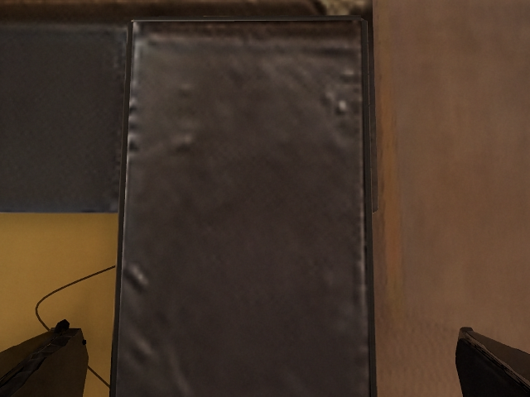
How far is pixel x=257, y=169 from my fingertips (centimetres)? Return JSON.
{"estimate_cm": 3}
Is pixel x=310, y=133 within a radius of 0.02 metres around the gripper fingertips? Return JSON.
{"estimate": false}
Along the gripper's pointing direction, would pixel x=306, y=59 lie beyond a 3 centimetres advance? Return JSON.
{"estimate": false}
